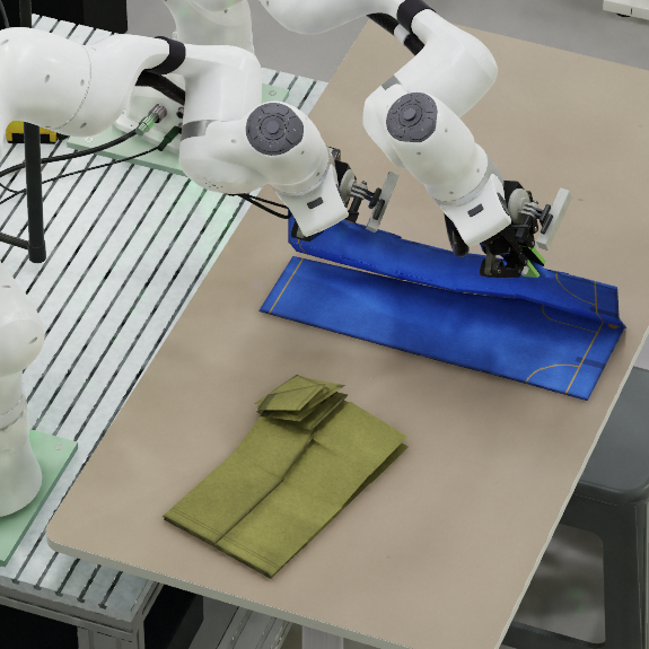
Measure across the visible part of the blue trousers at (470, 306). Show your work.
True span ≈ 46.8 cm
Edge pixels: (291, 258), (615, 346)
Span in pixels = √((615 - 291)² + (346 - 258)²) = 336 px
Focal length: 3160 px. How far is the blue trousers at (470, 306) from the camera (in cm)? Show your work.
Depth = focal length × true span / span in pixels = 3160 × 46.8 / 336 = 440.1 cm
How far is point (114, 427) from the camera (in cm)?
413.5
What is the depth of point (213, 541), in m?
3.97
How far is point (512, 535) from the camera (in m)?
4.00
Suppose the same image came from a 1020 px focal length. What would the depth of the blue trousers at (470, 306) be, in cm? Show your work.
Depth = focal length × true span / span in pixels = 1020 × 46.8 / 336 = 142.1 cm
